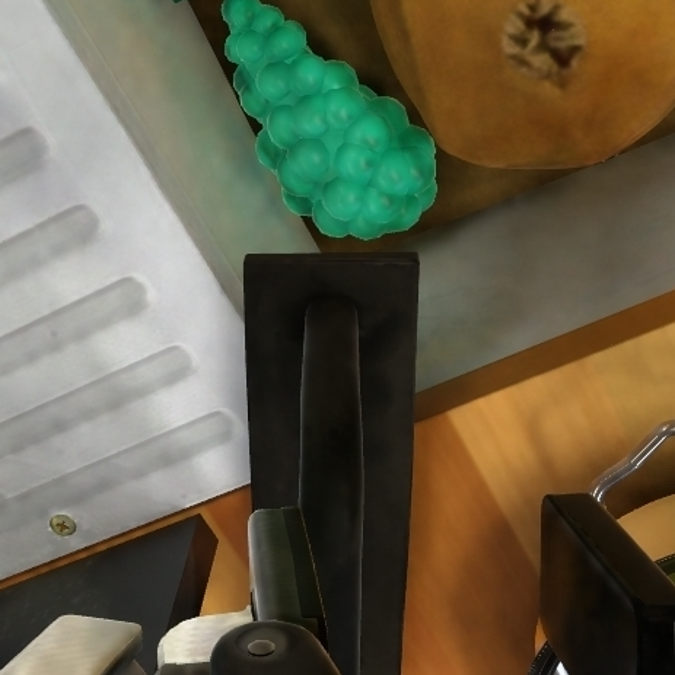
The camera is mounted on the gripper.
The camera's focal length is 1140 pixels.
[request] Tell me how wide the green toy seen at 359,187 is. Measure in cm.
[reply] 3.4 cm
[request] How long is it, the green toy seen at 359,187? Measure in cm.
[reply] 6.1 cm
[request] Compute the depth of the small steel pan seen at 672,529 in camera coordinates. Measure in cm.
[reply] 23.1 cm
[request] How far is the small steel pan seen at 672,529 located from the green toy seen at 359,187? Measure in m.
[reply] 0.112 m
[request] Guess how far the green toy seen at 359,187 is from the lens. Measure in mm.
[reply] 290 mm
